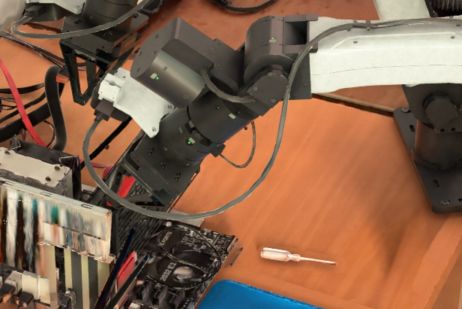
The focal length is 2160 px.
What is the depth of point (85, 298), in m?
2.409
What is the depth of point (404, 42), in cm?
205.2
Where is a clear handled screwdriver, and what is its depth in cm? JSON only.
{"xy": [286, 257], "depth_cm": 250.4}
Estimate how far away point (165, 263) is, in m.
2.494
